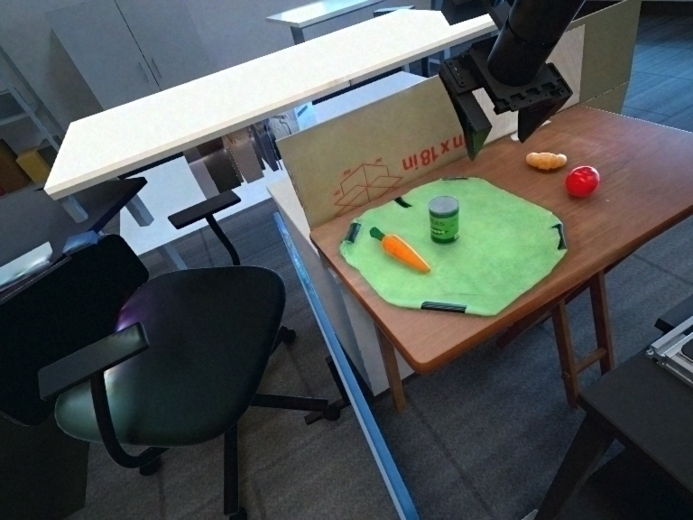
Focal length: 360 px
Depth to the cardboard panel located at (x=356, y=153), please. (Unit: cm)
roughly 63.8 cm
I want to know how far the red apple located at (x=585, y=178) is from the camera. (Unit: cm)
roughly 54.6 cm
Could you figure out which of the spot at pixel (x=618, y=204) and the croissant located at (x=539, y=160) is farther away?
the croissant located at (x=539, y=160)
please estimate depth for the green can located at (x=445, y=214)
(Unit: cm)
roughly 51.7 cm
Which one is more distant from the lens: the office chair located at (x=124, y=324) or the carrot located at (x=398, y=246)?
the office chair
